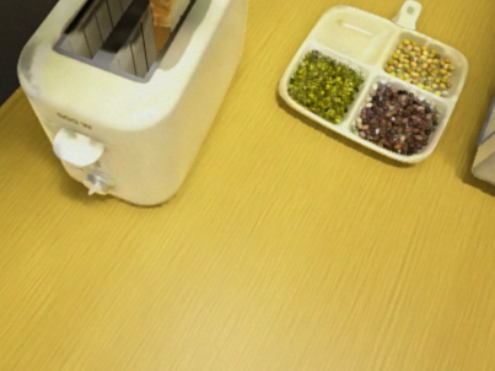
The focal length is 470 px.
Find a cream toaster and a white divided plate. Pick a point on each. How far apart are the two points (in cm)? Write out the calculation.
Cream toaster: pixel (103, 65), depth ≈ 34.1 cm
White divided plate: pixel (365, 33), depth ≈ 55.5 cm
Gap across the image ≈ 28.3 cm
Depth gap = 55.5 − 34.1 = 21.4 cm
Distance = √(gap across the image² + depth gap²) = √(28.3² + 21.4²) = 35.5 cm
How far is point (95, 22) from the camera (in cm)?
39.0
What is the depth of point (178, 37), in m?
0.349
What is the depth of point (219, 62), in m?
0.415
